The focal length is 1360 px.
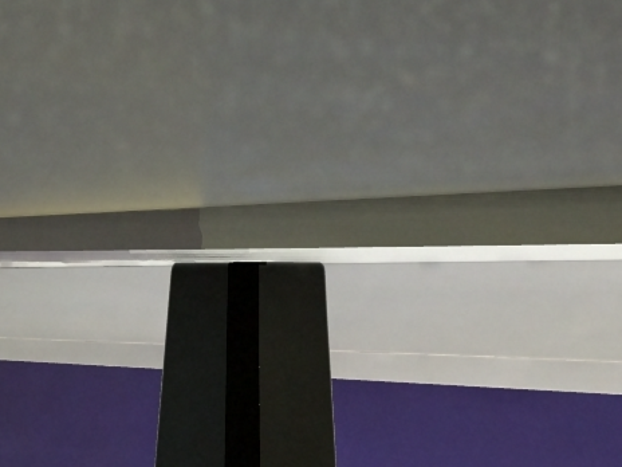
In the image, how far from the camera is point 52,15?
7.35 inches

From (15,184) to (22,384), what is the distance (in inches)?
15.90

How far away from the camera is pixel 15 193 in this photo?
63.3 centimetres

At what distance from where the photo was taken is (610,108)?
1.023ft

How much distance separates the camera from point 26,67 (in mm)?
235

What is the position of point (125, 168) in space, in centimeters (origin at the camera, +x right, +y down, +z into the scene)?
(-6.5, -2.3, 47.9)

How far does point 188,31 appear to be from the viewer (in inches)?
7.93

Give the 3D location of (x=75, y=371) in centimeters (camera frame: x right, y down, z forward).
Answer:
(-15.7, 9.2, 90.2)

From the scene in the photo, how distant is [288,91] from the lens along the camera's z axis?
0.898 feet

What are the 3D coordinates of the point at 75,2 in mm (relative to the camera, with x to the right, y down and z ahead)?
(-31, -30, 178)

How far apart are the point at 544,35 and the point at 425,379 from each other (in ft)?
1.512

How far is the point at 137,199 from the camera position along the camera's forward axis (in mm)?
699

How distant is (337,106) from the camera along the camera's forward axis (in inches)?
11.84

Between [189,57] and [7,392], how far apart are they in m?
0.761

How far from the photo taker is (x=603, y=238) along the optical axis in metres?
0.637
